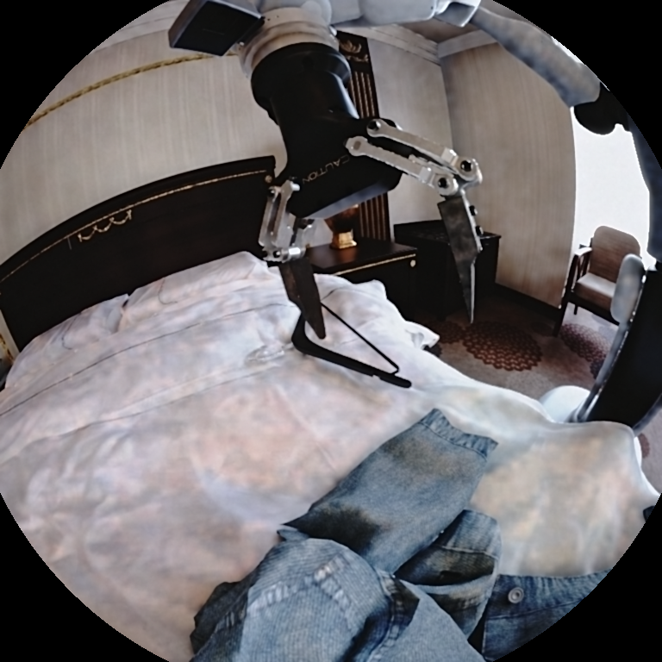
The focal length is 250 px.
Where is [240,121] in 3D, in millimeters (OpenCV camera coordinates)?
(-515, -1183, 1029)

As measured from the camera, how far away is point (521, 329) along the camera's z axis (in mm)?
1496

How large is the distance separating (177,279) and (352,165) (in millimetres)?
1156

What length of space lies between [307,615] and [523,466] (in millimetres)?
273

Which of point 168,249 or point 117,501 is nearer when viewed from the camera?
point 117,501

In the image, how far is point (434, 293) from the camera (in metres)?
1.701

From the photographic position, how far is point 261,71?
3.58 inches

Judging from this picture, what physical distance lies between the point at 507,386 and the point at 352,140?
4.586 ft

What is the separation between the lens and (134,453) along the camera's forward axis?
0.295 m

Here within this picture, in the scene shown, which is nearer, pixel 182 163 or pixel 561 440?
pixel 561 440

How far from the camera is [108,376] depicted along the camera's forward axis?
1.315ft

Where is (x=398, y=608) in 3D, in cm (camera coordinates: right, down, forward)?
(4.2, 17.2, 8.5)

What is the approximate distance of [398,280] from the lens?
133.3 cm

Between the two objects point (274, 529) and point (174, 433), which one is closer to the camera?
point (274, 529)

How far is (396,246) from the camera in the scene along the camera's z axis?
1.336m

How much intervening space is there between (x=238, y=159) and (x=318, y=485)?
4.816 feet

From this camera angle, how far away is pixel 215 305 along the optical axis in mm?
644
